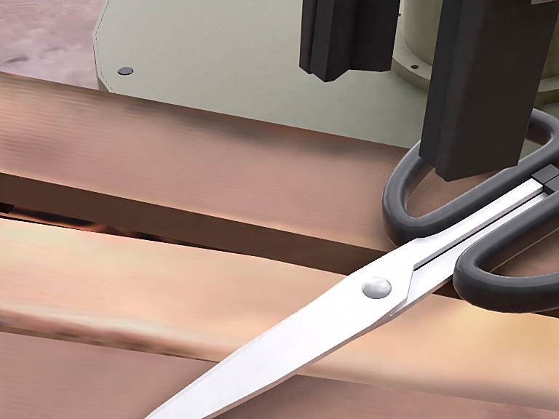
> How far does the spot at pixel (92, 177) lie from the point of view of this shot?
0.470 meters
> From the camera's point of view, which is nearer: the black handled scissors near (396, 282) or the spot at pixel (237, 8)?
the black handled scissors near (396, 282)
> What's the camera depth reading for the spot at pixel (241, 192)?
0.464 meters
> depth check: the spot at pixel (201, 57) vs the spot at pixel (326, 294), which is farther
the spot at pixel (201, 57)
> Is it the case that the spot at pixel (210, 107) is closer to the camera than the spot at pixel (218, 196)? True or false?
false
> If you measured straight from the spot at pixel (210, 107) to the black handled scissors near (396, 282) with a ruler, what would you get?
0.749 meters
